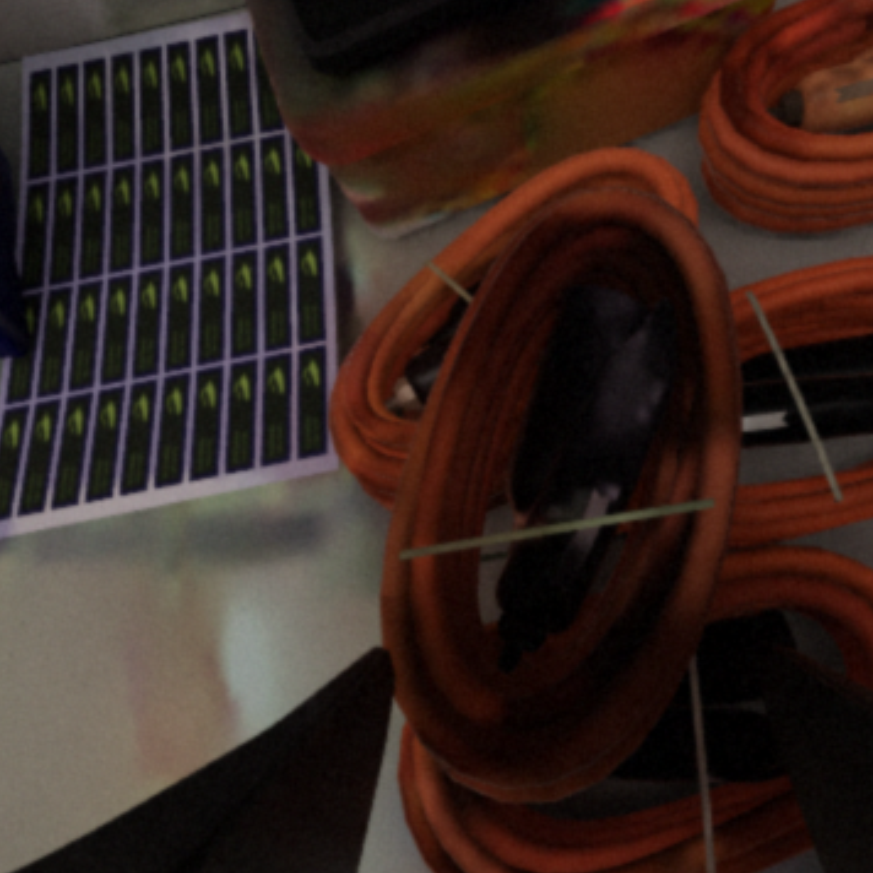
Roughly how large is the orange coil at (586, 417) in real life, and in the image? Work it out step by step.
Actual size ≈ 14.0 cm
Endpoints: (492, 796), (644, 191)
Size in pixels = √((644 − 492)² + (796 − 191)²) = 624 px
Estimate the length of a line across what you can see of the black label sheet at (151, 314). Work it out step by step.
Actual size ≈ 21.0 cm
Endpoints: (147, 32), (154, 507)
Size in pixels = √((154 − 147)² + (507 − 32)²) = 475 px
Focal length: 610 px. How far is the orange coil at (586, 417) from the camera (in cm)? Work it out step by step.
Distance = focal length × actual size ÷ size in pixels = 610 × 14.0 ÷ 624 = 13.7 cm
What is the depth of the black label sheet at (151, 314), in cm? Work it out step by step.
Distance = focal length × actual size ÷ size in pixels = 610 × 21.0 ÷ 475 = 27.0 cm
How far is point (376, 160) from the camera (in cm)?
21.2
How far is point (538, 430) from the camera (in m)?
0.153
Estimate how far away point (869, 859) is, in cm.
8.5
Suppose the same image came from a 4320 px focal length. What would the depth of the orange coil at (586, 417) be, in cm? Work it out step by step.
Distance = focal length × actual size ÷ size in pixels = 4320 × 14.0 ÷ 624 = 96.9 cm
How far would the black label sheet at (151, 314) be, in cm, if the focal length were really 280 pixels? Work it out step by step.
Distance = focal length × actual size ÷ size in pixels = 280 × 21.0 ÷ 475 = 12.4 cm
